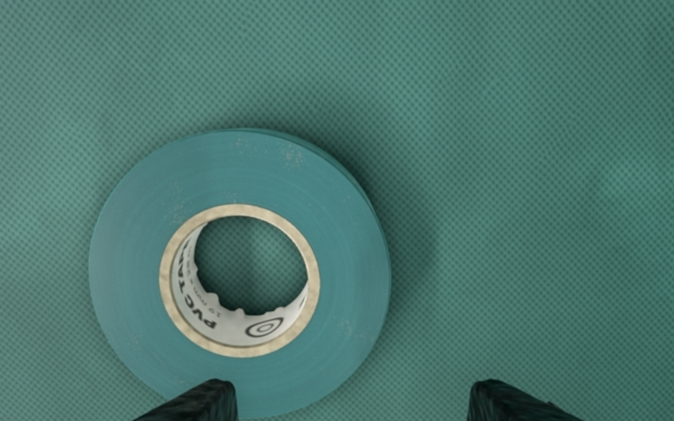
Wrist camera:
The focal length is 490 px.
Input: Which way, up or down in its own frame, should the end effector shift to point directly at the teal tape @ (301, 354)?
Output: Down.
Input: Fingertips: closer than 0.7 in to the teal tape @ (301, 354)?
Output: Nope.
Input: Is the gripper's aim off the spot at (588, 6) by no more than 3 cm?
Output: Nope.
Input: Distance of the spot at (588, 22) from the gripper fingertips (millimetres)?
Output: 108 mm.
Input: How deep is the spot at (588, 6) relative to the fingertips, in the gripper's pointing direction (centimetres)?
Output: 6.8 cm.
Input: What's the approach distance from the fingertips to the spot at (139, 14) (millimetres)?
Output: 67 mm.
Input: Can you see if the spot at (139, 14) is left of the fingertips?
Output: Yep.
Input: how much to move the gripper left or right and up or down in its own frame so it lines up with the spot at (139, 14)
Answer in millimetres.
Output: 52 mm to the left; 60 mm up.
